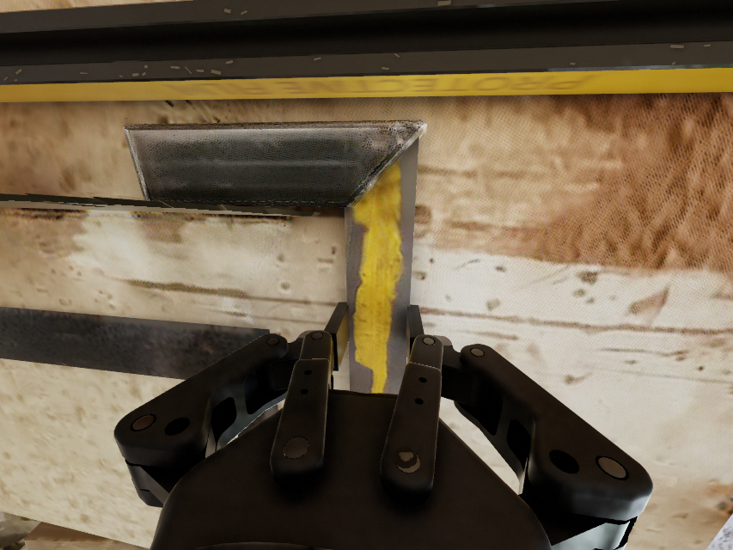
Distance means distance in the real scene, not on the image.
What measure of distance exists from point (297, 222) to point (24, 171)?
7.52 inches

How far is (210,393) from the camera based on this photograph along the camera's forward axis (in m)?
0.09

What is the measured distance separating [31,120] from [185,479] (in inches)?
9.63

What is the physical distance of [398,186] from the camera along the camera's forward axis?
132 millimetres

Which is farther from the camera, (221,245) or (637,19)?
(221,245)

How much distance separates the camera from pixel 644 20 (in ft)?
0.34

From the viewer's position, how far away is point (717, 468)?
0.18 m

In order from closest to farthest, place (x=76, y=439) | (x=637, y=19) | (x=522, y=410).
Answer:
1. (x=522, y=410)
2. (x=637, y=19)
3. (x=76, y=439)

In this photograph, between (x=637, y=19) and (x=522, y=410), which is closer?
(x=522, y=410)

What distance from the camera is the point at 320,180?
12.8cm

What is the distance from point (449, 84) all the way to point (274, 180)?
90 mm

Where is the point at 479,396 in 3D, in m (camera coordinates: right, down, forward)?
(0.045, 0.047, 0.106)

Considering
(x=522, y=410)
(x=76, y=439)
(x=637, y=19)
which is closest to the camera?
(x=522, y=410)

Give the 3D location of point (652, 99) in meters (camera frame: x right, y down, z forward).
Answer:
(0.131, -0.081, 0.124)

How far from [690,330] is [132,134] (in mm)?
313

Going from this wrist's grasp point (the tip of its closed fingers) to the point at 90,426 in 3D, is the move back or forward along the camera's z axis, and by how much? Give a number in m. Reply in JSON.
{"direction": "forward", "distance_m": 0.090}

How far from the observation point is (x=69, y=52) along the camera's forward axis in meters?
0.14

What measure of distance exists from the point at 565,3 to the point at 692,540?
0.35m

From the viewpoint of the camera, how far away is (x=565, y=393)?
0.574 feet

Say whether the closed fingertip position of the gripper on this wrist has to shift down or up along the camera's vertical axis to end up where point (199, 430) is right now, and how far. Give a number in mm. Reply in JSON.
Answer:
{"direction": "down", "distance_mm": 17}

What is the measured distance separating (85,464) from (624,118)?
19.87 inches

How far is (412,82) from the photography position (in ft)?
0.39

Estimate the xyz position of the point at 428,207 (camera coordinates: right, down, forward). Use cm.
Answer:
(3.5, -3.8, 15.2)

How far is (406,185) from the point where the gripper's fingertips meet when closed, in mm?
77

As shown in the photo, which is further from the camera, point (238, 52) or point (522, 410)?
point (238, 52)

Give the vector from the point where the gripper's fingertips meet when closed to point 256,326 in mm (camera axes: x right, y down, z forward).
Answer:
(-85, 11, 30)

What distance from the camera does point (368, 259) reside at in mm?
146
